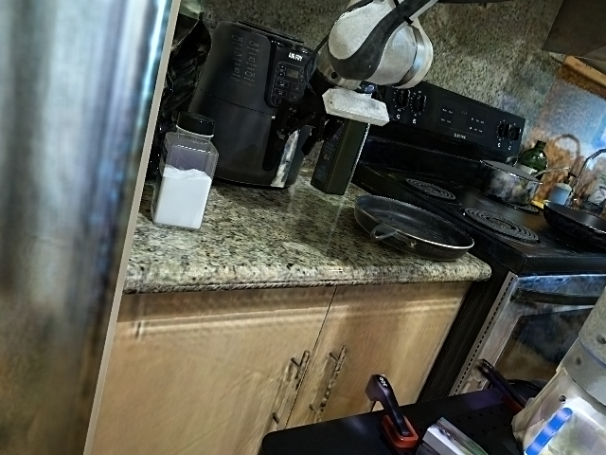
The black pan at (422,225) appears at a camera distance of 115.4 centimeters.
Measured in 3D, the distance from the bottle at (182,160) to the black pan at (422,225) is 67.3 centimeters.
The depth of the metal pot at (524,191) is 154.7 centimeters.
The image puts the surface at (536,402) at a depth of 55.0 centimeters.
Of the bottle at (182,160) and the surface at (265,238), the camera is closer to the bottle at (182,160).
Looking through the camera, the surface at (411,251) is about 93.3 centimeters away.
